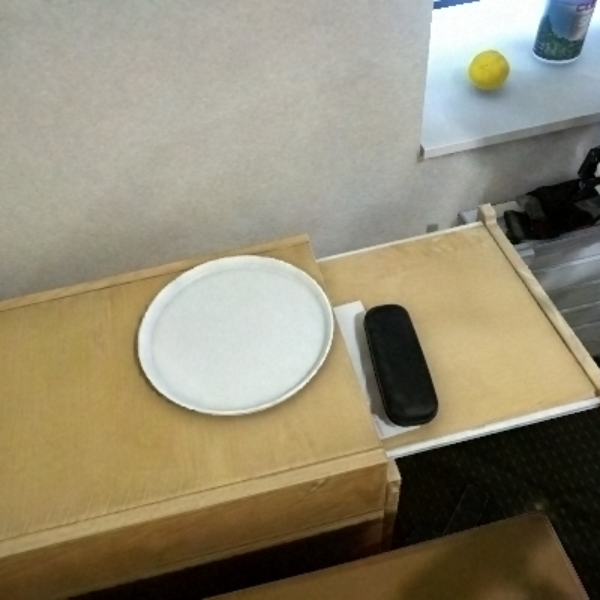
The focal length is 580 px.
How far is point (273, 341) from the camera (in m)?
0.771
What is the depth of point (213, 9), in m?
0.730
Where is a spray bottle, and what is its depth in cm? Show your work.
Pixel: (566, 30)
Opposite edges: (538, 23), (586, 35)
Size in pixels = √((586 - 538)² + (35 - 23)²) = 49 px
Physical size ≈ 8.4 cm
Distance = focal length · physical size / size in pixels = 580 · 8.4 / 49 = 99.4 cm
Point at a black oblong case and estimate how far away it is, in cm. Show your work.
Pixel: (404, 377)
Opposite edges: (375, 372), (424, 358)
Size in pixels = √((424 - 375)² + (372 - 358)²) = 51 px
Physical size ≈ 6.5 cm
Distance = focal length · physical size / size in pixels = 580 · 6.5 / 51 = 73.9 cm
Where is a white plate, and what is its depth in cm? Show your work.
Pixel: (246, 311)
Opposite edges: (138, 335), (333, 335)
Size in pixels = 333 - 138 = 195 px
Physical size ≈ 26.5 cm
Distance = focal length · physical size / size in pixels = 580 · 26.5 / 195 = 78.8 cm
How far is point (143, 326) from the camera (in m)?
0.795
